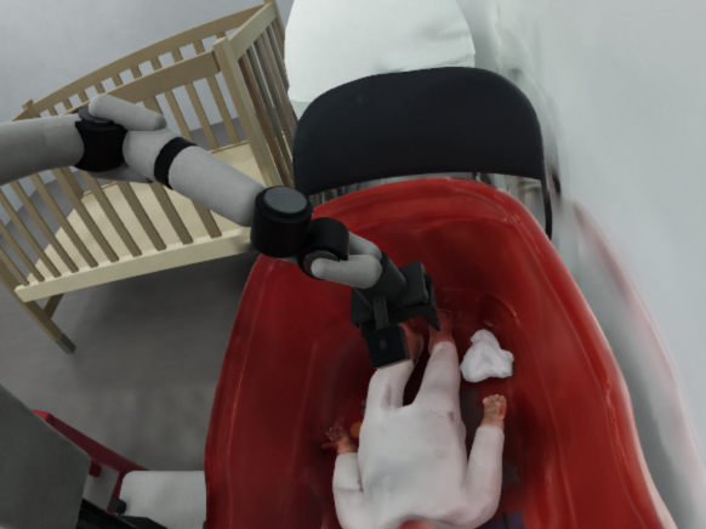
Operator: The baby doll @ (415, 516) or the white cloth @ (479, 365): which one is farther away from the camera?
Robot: the white cloth
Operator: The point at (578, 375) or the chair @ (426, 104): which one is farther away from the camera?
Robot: the chair @ (426, 104)
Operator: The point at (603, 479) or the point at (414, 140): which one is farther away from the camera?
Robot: the point at (414, 140)
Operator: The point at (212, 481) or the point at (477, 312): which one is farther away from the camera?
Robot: the point at (477, 312)
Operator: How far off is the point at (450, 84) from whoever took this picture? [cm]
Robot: 71.3 cm
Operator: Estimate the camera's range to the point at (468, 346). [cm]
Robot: 71.5 cm
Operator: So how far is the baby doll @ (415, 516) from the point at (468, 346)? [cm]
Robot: 32.2 cm
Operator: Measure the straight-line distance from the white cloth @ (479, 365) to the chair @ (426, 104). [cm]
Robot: 44.3 cm
